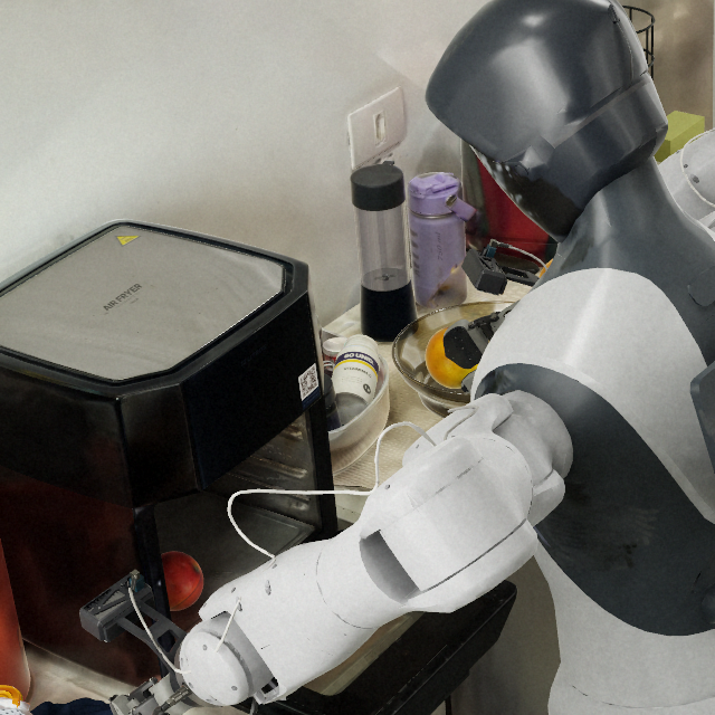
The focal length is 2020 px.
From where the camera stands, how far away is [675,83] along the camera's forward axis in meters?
3.518

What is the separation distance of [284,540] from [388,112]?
775 mm

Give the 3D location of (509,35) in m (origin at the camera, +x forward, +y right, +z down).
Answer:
(1.853, 0.140, -0.296)

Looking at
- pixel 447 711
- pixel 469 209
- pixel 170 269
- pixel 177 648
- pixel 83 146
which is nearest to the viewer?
pixel 177 648

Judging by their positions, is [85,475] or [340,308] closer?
[85,475]

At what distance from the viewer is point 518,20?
1.849m

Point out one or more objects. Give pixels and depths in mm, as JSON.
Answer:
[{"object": "clear blender bottle", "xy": [385, 313], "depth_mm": 2761}]

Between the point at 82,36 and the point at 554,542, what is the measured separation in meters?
0.830

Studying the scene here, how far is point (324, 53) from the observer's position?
2.708 metres

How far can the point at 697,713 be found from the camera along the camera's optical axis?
6.673 ft

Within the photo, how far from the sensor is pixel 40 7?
227.5cm

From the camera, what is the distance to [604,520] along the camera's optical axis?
193.5 cm

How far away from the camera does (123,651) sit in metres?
2.151

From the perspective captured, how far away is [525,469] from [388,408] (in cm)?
89.9

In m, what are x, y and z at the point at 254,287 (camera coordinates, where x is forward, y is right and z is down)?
(2.141, -0.110, -0.074)

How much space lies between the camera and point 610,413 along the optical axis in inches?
72.98

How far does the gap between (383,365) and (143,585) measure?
0.741 m

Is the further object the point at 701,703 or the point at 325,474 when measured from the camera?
the point at 325,474
